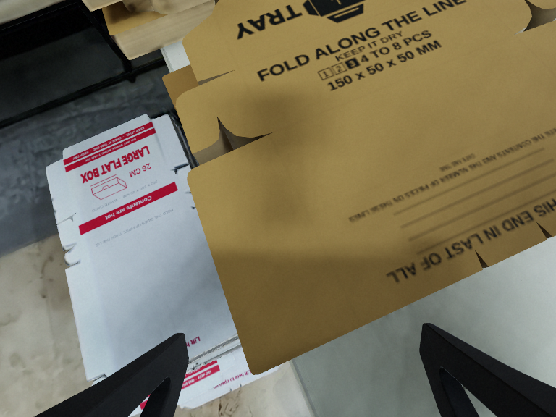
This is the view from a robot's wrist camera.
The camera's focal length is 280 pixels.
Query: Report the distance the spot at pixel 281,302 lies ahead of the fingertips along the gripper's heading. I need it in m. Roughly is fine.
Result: Still 0.02 m.
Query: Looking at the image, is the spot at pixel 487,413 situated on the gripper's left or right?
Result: Right, that's it.
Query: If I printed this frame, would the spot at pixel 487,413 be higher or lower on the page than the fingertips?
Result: In the frame, the spot at pixel 487,413 appears lower than the fingertips.
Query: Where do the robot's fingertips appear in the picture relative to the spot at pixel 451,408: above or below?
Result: The robot's fingertips appear above the spot at pixel 451,408 in the picture.
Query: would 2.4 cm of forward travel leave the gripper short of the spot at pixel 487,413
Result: Yep.
